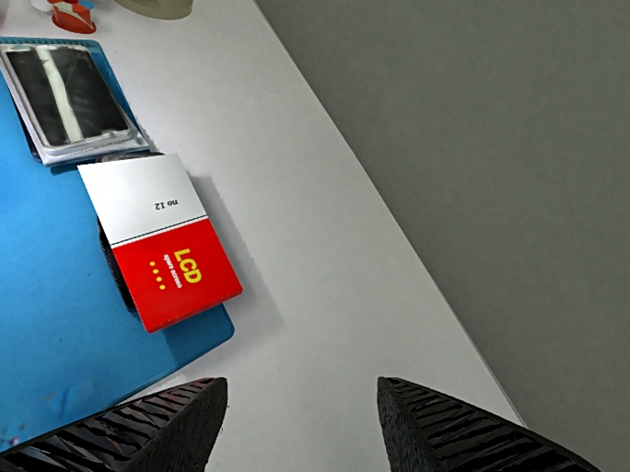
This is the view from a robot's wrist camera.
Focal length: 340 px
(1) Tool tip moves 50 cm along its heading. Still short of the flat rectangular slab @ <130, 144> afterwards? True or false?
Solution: False
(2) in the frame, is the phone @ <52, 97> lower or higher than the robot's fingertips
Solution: Higher
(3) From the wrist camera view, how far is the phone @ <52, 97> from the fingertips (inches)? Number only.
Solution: 16.8
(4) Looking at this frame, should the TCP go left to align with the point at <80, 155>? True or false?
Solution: True
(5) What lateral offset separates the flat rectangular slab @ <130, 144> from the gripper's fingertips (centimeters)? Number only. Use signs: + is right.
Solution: -20.7
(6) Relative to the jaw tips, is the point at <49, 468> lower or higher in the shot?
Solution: Lower
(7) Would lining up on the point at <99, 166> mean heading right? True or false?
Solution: False
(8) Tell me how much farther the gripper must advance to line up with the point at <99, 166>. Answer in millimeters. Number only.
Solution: 236
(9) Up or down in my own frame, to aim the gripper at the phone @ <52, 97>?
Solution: up
